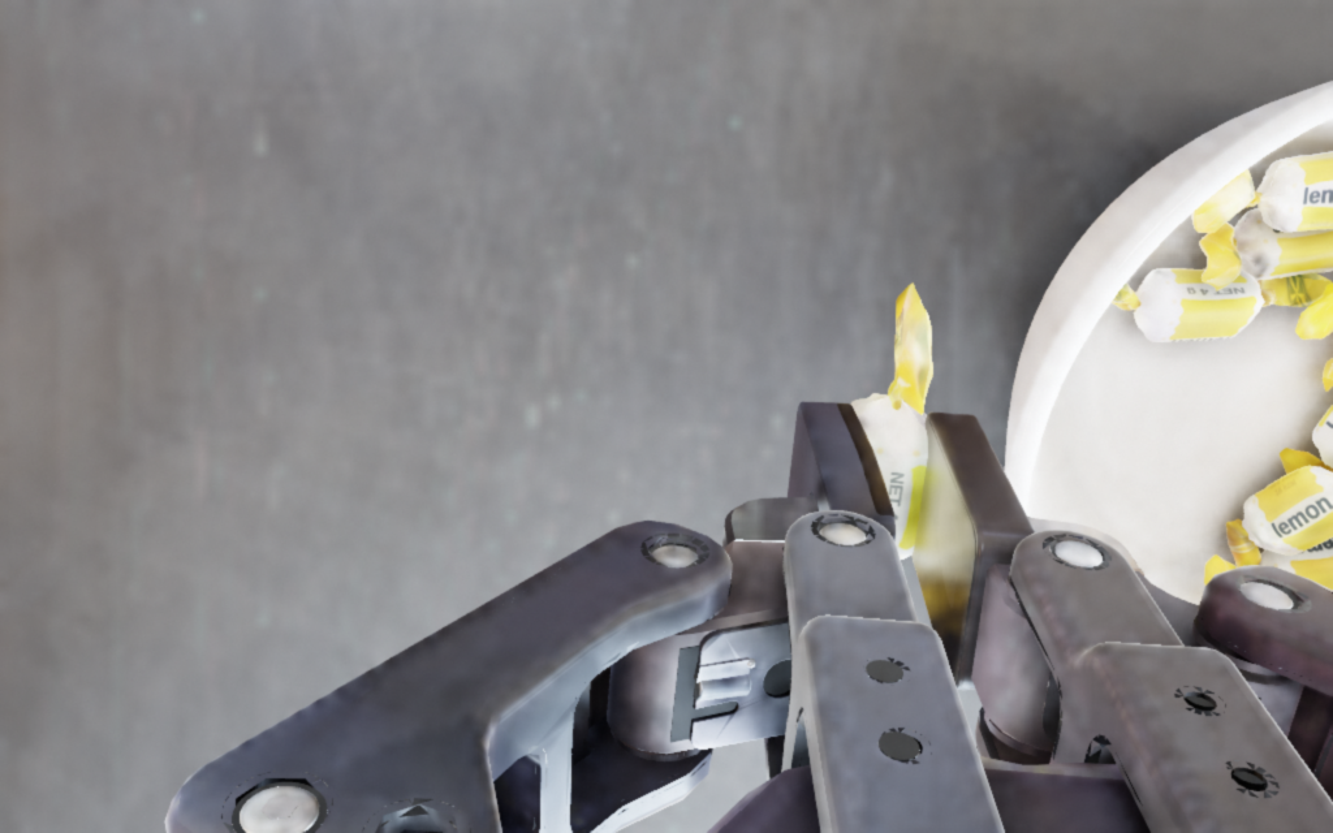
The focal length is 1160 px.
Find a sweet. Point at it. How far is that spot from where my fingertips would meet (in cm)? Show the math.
Where the fingertips would meet: pixel (880, 468), depth: about 16.8 cm
Sweet: pixel (1277, 522), depth: about 26.7 cm
Forward = object depth - fingertip depth = 26.7 - 16.8 = 9.9 cm
Right of the fingertips: about 11.0 cm
Down from the fingertips: about 1.7 cm
Distance = sqrt(forward^2 + right^2 + down^2) = sqrt(9.9^2 + 11.0^2 + 1.7^2) = 14.9 cm
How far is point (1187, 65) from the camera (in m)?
0.249
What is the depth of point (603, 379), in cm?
28.0
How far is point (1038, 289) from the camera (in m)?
0.269
